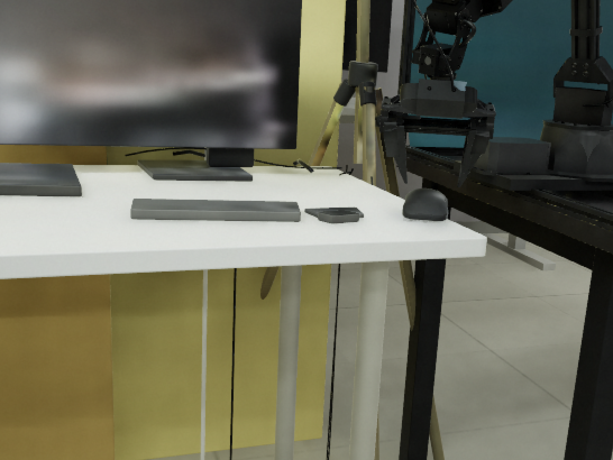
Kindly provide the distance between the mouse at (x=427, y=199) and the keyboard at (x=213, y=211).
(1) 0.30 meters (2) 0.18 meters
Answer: (1)
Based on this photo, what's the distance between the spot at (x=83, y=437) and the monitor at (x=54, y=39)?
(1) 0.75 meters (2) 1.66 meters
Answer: (1)
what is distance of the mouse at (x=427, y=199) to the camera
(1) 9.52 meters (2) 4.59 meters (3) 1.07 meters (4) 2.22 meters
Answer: (3)
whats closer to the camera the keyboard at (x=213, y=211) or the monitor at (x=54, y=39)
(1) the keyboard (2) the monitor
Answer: (1)
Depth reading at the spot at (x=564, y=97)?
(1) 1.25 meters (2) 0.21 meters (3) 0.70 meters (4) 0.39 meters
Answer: (1)
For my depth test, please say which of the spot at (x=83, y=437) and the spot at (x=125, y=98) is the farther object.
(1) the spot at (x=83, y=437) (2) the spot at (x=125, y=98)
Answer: (1)
